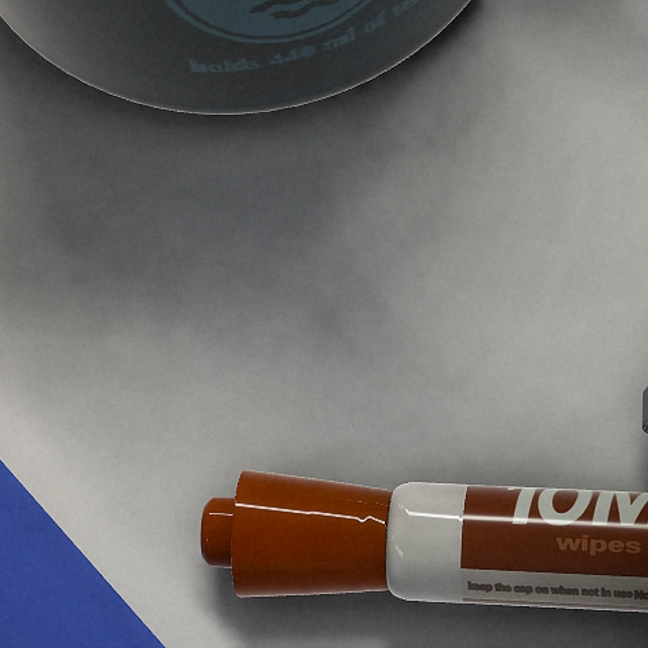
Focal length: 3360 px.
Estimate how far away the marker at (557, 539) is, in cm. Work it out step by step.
Actual span ≈ 1.7 cm
Edges: (555, 607), (560, 489)
Span in the image = √((560 − 555)² + (607 − 489)²) = 118 px
Depth = focal length × actual span ÷ span in the image = 3360 × 1.7 ÷ 118 = 48.4 cm
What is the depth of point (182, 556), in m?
0.508
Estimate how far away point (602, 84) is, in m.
0.531
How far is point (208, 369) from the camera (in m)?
0.520
